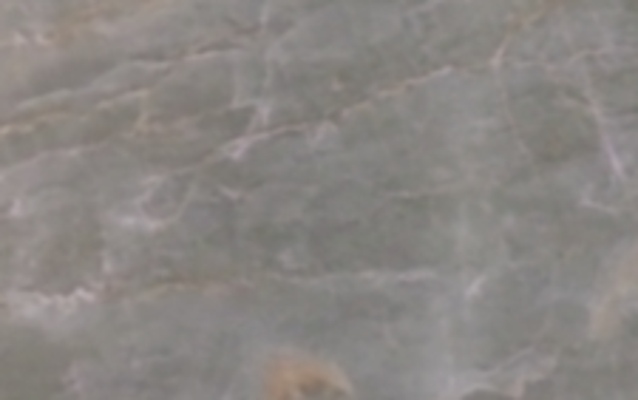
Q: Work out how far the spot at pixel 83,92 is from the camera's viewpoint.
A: Approximately 333 mm.
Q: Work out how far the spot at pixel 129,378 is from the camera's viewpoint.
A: Approximately 326 mm.
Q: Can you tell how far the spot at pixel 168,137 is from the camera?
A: Approximately 330 mm.
